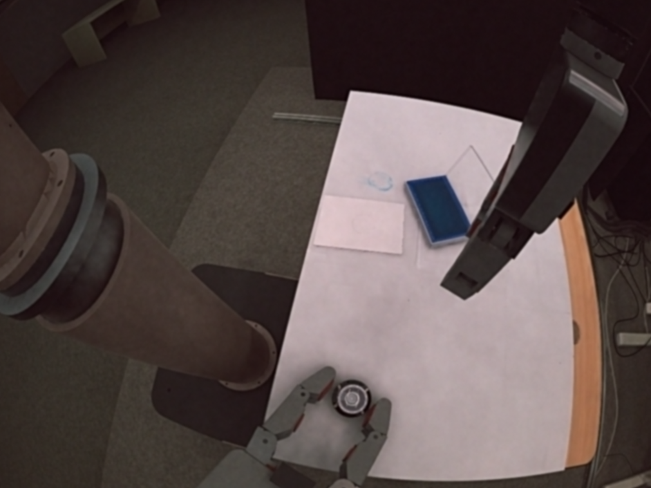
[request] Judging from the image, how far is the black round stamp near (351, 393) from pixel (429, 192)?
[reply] 374mm
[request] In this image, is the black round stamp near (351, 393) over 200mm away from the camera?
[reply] yes
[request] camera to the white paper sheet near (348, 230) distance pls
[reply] 512mm
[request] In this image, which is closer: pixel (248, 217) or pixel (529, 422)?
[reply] pixel (529, 422)
